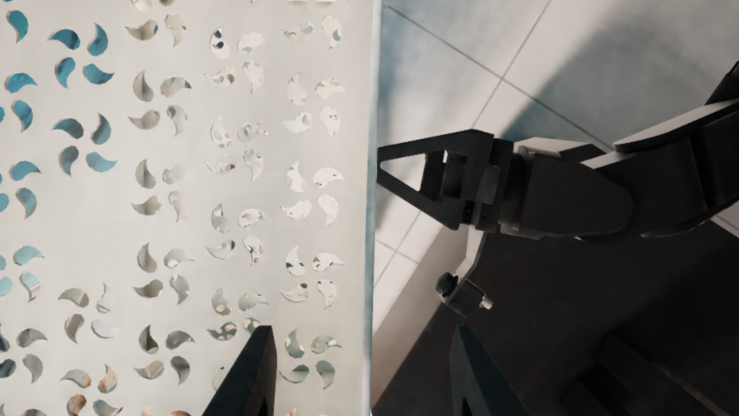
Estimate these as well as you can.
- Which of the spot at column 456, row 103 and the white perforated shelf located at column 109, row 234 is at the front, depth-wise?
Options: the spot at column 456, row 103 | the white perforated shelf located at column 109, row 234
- the white perforated shelf located at column 109, row 234
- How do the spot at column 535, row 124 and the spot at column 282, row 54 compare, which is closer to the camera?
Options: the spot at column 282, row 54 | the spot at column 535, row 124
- the spot at column 282, row 54
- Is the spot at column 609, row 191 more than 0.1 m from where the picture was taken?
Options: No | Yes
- Yes
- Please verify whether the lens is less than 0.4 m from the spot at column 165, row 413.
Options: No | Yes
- Yes
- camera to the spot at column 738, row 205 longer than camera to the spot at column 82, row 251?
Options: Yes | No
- Yes
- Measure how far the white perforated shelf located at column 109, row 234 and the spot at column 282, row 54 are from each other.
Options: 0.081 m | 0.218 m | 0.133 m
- 0.081 m
